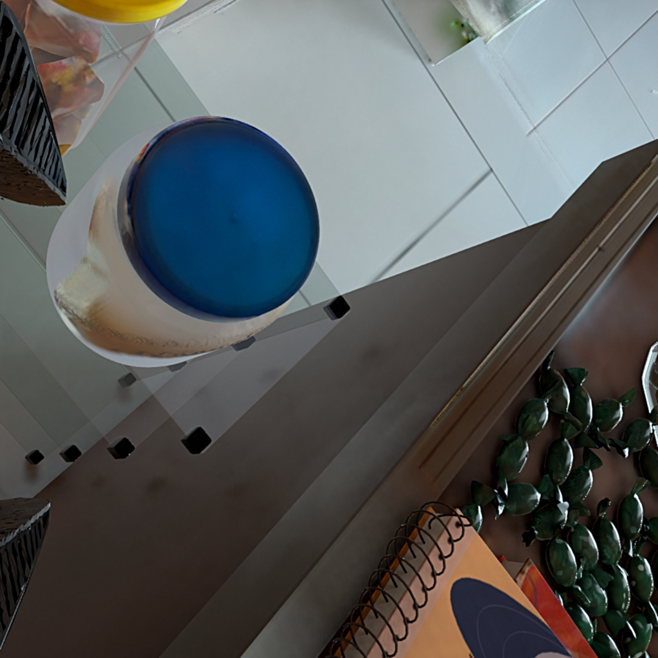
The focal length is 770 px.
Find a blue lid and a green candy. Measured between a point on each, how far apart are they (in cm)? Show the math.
Blue lid: pixel (187, 242), depth ≈ 42.2 cm
Green candy: pixel (506, 454), depth ≈ 41.3 cm
Difference in the image plane ≈ 20.8 cm
Depth difference = 42.2 − 41.3 = 0.9 cm
Distance = √(difference in the image plane² + depth difference²) = √(20.8² + 0.9²) = 20.8 cm
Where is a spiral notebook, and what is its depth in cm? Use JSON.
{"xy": [462, 609], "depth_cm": 33.9}
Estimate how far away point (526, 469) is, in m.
0.433
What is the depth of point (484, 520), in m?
0.411
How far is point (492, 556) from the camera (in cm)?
35.3
